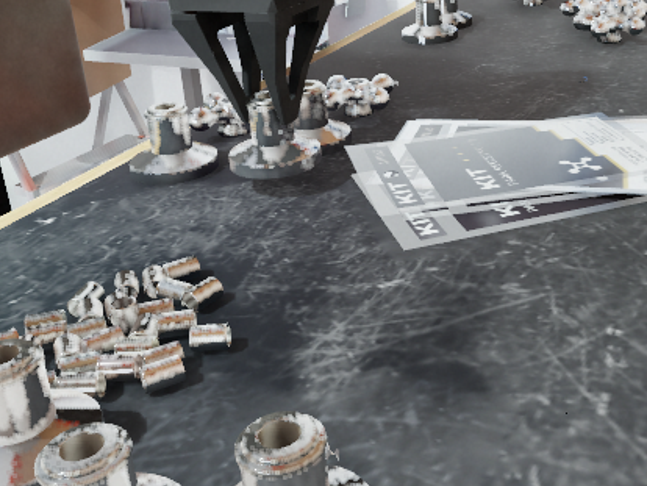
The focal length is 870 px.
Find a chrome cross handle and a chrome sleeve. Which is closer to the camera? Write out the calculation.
Chrome cross handle: at (338, 94), depth ≈ 64.1 cm
Chrome sleeve: at (66, 380), depth ≈ 34.4 cm
Comparison: 34.4 < 64.1
Closer to the camera: chrome sleeve
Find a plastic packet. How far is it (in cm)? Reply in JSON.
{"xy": [518, 164], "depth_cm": 52.5}
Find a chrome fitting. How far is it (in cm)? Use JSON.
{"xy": [246, 160], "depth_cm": 51.8}
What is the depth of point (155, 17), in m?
1.704
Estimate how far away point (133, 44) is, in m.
1.637
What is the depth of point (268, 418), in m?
0.266
